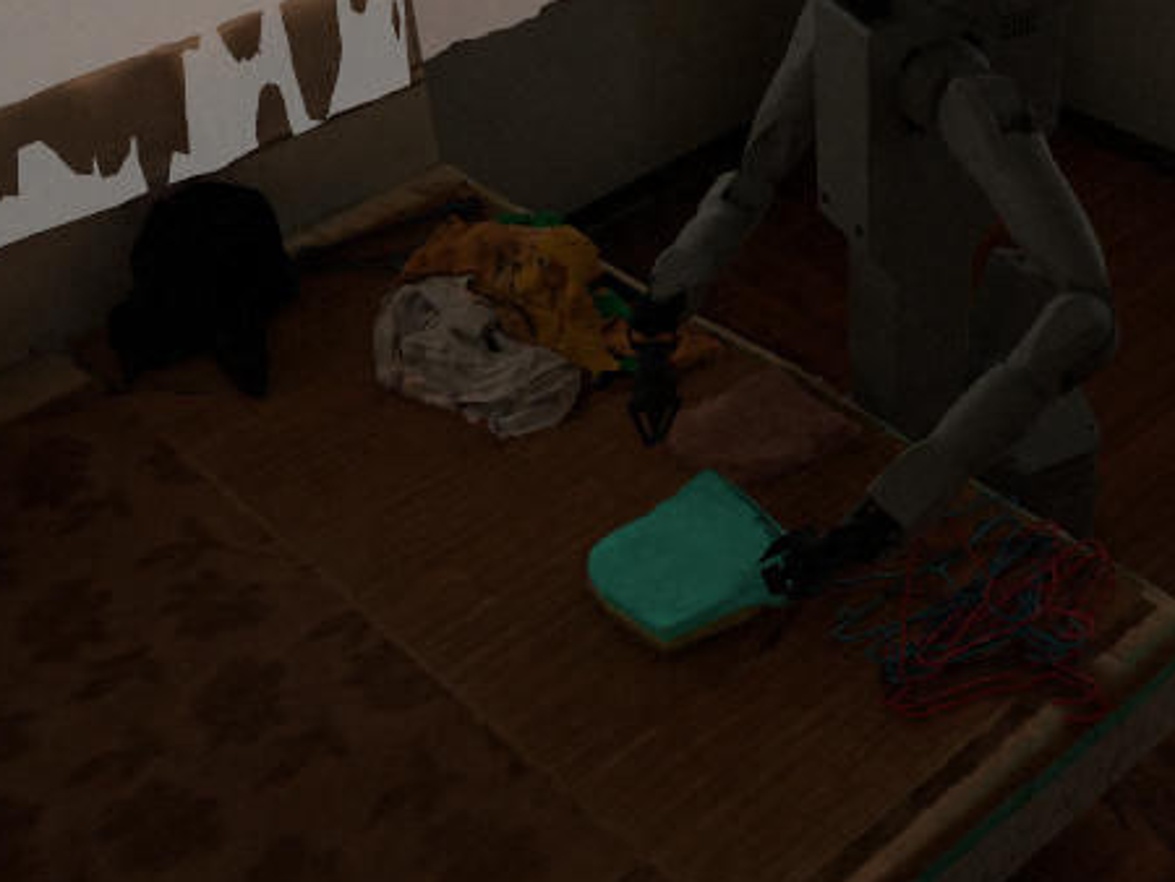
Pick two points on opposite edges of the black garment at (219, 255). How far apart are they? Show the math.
Actual span: about 35.8 cm
Endpoints: (184, 360), (243, 188)
Span in the image = sqrt((243 - 184)^2 + (360 - 188)^2) = 182 px
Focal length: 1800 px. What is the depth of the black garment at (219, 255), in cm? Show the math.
Distance = focal length * actual span / span in the image = 1800 * 35.8 / 182 = 354.1 cm
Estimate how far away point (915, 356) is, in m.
3.273
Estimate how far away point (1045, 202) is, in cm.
270.3
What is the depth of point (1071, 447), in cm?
341.9
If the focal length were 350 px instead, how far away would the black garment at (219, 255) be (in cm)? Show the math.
Distance = focal length * actual span / span in the image = 350 * 35.8 / 182 = 68.8 cm
